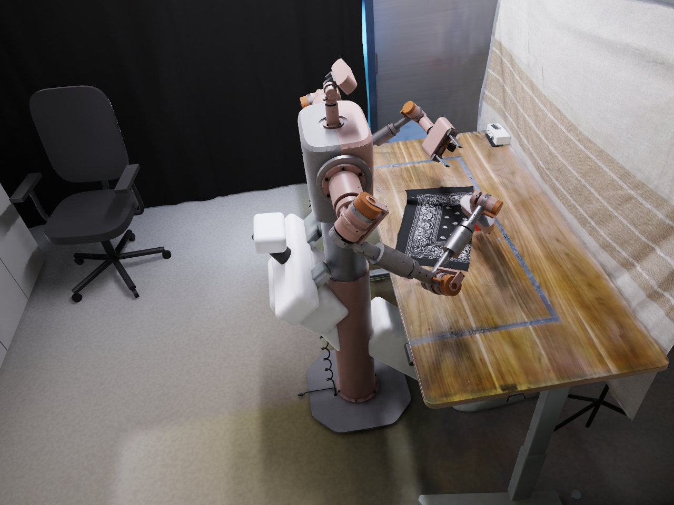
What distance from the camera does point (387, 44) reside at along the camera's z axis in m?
3.396

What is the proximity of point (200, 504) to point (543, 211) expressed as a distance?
1870 millimetres

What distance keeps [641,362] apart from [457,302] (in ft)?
1.847

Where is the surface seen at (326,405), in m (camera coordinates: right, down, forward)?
(-0.052, 0.731, 2.465)

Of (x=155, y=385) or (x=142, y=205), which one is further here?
(x=142, y=205)

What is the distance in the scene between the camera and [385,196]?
7.377ft

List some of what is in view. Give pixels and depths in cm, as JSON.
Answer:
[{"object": "white box", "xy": [501, 139], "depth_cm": 246.6}]

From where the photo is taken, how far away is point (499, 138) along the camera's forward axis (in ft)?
8.077

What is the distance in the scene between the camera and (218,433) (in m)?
2.419

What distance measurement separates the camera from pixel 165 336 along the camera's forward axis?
2894 mm

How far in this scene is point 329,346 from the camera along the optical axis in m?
2.751

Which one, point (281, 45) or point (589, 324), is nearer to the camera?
point (589, 324)

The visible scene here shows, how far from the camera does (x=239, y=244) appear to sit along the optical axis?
345.5cm

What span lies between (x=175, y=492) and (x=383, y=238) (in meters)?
1.413

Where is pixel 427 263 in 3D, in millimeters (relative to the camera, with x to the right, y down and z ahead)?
(336, 42, 1905)

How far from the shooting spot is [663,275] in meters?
1.515

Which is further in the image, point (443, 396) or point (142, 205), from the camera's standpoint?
point (142, 205)

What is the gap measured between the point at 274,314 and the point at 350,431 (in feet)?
2.835
